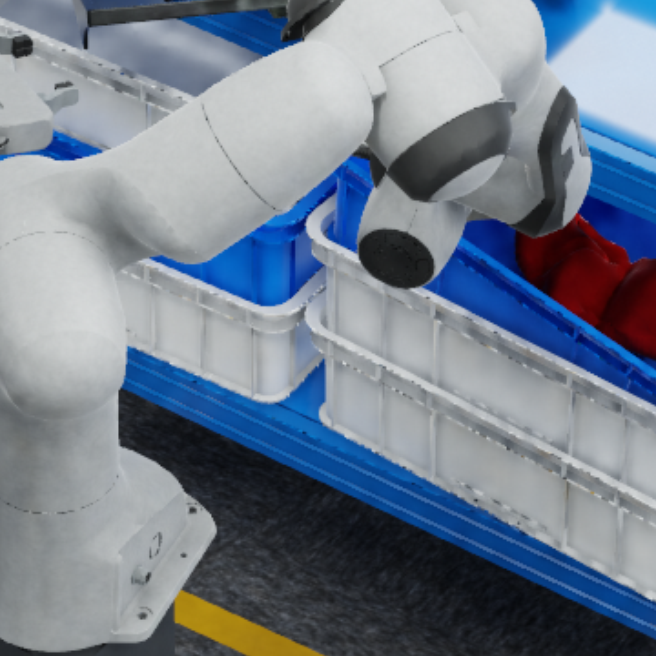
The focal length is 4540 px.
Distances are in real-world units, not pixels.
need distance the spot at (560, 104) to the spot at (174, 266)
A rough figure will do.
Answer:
3 feet.
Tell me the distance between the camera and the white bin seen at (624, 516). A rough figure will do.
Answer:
15 feet.
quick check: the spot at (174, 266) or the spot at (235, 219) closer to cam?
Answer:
The spot at (235, 219).
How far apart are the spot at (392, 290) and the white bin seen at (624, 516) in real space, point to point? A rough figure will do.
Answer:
1 foot.
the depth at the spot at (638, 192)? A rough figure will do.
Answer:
14 feet.
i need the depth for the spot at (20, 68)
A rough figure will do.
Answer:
15 feet.
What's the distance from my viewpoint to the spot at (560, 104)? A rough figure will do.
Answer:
12 feet.
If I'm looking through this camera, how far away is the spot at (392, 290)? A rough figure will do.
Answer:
15 feet.
